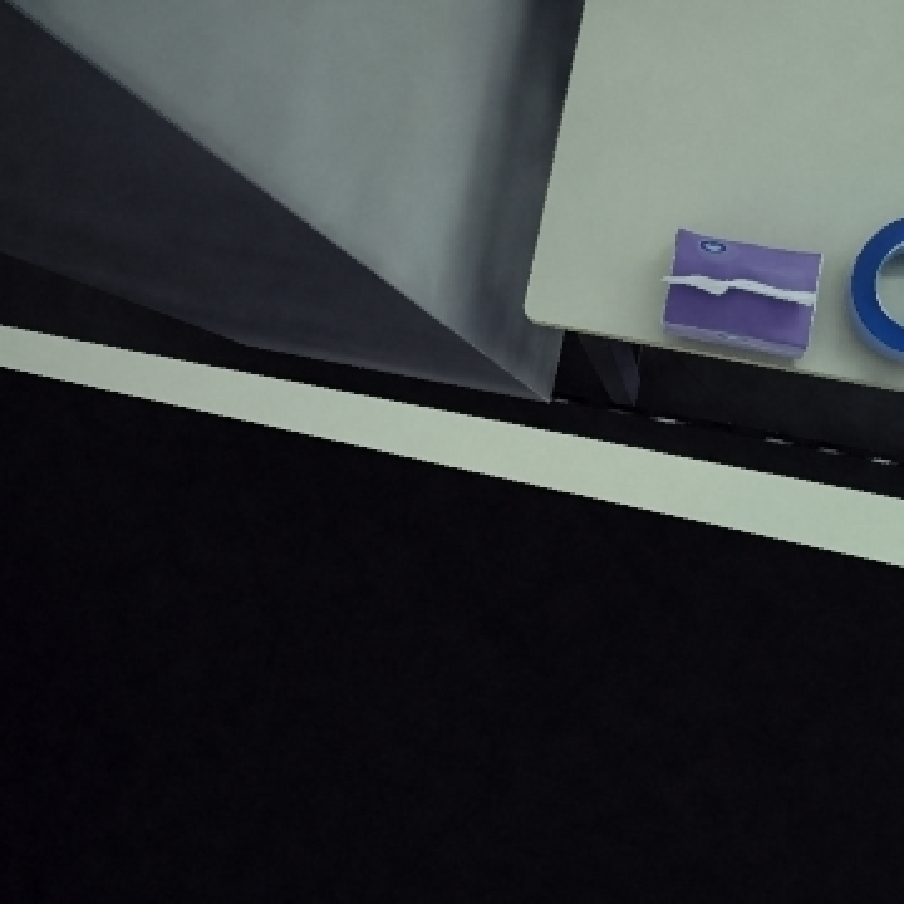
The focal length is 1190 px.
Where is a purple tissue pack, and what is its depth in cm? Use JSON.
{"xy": [762, 302], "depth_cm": 99.2}
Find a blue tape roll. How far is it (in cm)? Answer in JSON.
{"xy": [882, 337], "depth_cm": 100.2}
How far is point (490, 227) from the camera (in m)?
1.231
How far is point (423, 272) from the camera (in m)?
1.014
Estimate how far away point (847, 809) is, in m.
1.778
